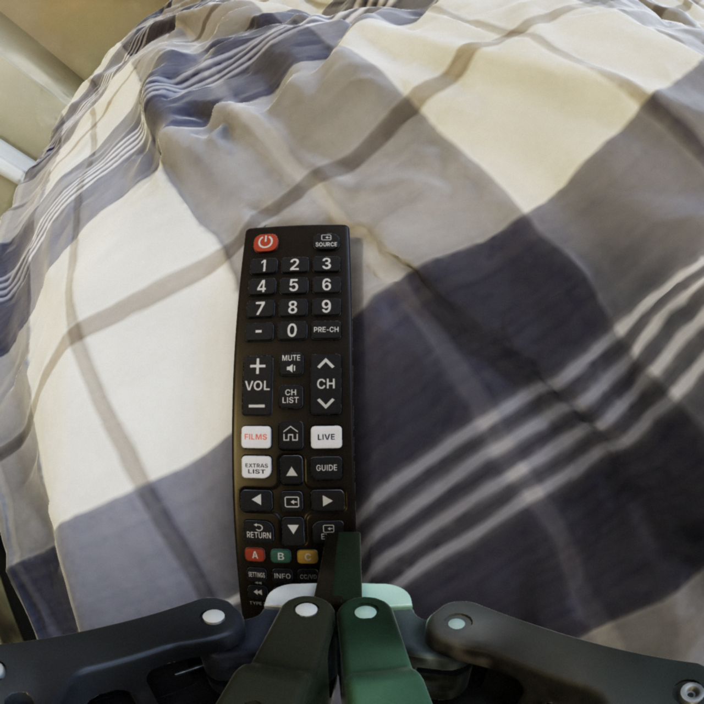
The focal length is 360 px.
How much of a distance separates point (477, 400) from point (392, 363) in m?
0.033

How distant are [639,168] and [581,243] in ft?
0.138

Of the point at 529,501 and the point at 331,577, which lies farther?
the point at 529,501

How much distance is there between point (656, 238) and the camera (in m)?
0.088

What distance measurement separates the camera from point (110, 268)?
148 millimetres

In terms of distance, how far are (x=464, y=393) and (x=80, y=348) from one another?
17.3 cm

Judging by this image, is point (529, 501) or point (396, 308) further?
point (396, 308)

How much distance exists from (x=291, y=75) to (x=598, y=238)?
17.7 cm

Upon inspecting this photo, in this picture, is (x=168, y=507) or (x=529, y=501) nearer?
(x=529, y=501)

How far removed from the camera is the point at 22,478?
157 millimetres

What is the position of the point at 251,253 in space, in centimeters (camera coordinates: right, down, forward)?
(-3.9, -3.8, 13.1)

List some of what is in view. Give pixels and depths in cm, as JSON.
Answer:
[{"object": "black remote control", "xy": [304, 344], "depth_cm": 12.2}]

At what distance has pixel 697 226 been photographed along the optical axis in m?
0.076

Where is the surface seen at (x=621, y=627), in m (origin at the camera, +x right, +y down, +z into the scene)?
(0.095, 0.097, 0.072)

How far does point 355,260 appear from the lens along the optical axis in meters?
0.145

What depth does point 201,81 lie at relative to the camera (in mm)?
194

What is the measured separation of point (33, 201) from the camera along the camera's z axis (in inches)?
10.56

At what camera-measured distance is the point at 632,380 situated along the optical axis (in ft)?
0.309
